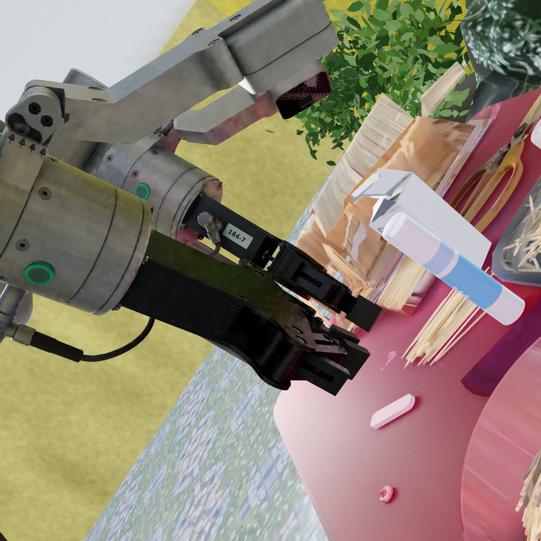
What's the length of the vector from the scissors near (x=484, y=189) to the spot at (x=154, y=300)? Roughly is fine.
38 centimeters

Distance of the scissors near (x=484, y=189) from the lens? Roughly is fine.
56 centimeters

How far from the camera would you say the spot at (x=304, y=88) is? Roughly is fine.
44 centimeters

